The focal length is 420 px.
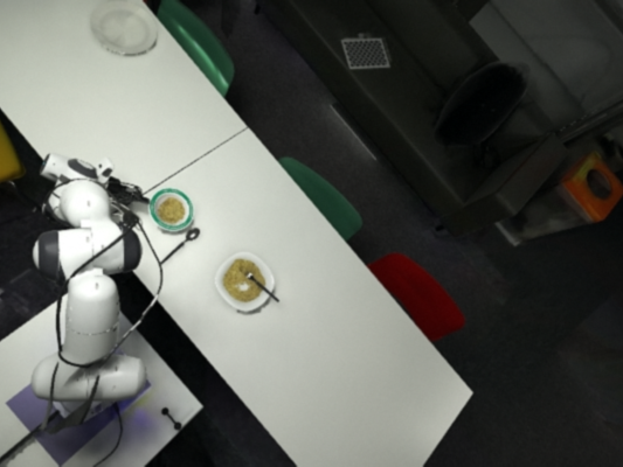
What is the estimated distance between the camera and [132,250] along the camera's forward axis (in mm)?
927

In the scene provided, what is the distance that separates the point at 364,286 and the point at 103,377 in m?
1.094

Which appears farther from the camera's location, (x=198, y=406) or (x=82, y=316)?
(x=198, y=406)

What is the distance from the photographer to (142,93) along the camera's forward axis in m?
1.667

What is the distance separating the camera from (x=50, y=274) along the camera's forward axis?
2.783ft

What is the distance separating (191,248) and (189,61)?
0.836 metres

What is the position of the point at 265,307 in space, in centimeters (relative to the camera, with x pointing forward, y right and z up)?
(160.9, -17.7, -28.7)

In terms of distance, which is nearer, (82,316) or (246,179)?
(82,316)

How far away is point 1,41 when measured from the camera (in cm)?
152.2

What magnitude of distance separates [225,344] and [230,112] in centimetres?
97.2

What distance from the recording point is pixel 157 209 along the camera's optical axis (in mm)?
1527

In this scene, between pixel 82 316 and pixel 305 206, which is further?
pixel 305 206

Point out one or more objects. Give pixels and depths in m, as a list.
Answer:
- round plate (132,22): 1.732 m
- white oval bowl (249,307): 1.547 m
- red chair (445,318): 1.955 m

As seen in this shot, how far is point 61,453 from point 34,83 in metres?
1.296

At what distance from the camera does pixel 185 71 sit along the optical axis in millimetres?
1766

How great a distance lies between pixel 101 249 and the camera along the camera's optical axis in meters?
0.887

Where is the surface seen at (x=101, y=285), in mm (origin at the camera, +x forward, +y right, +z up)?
(864, -445, -110)

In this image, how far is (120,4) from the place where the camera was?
1.716 metres
